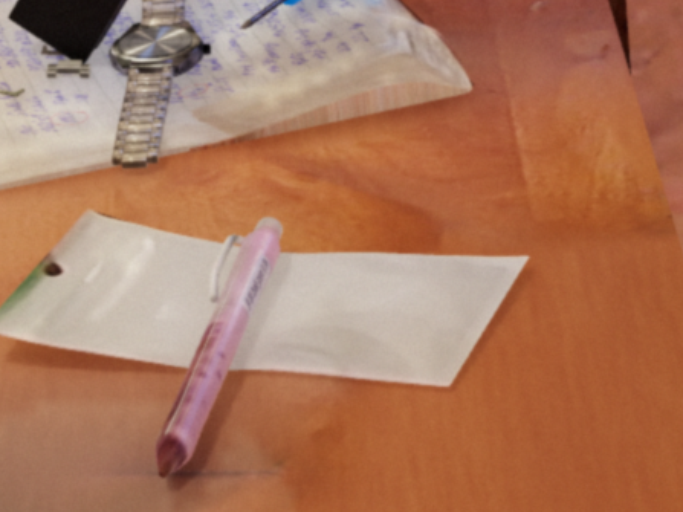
Depth-wise, which is further back, the pink pen @ (171,453) or the silver watch @ (139,60)?
the silver watch
depth from camera for the white rectangular packet @ (367,329)
Measure in m. Round it.
1.2 m
Would you say the spot at (281,338) or the spot at (139,8) is farther from the camera?
the spot at (139,8)
What's the range from the camera to the spot at (207,95)? Measure in m. Round it.
1.4 m
Is the gap between the camera and the spot at (231,115) smaller than 1 m? Write 1 for yes and 0 for no.
0
What's the z-distance of the spot at (385,309) from the camera? Measure in m. Round it.
1.2 m
What's the z-distance of the spot at (164,341) from the camera? Measure in m. Round it.
1.2 m
